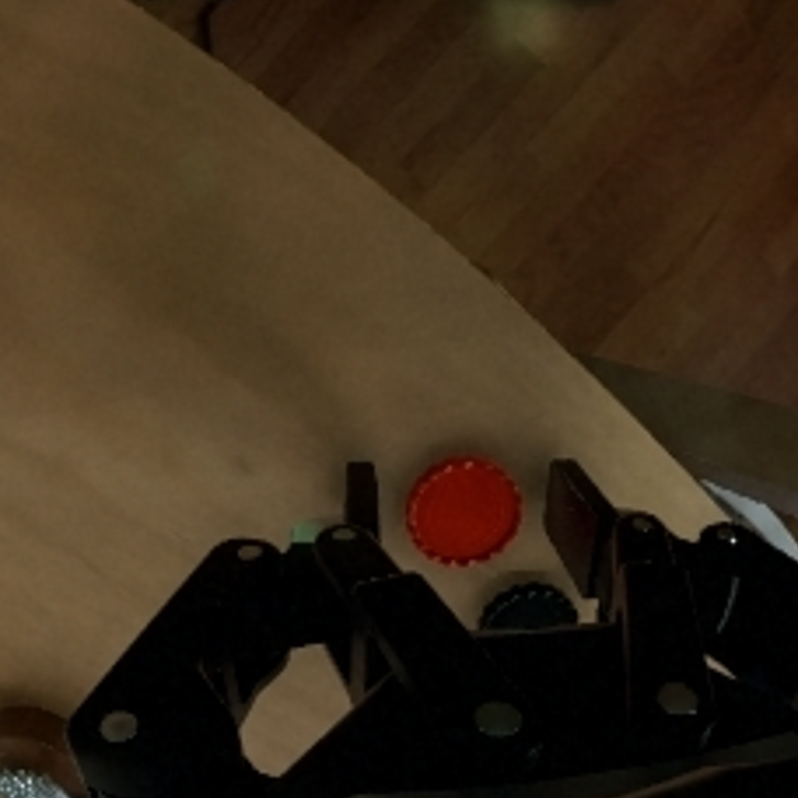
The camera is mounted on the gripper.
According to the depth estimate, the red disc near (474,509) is 17.3 cm from the camera.
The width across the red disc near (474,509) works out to 3.2 cm.
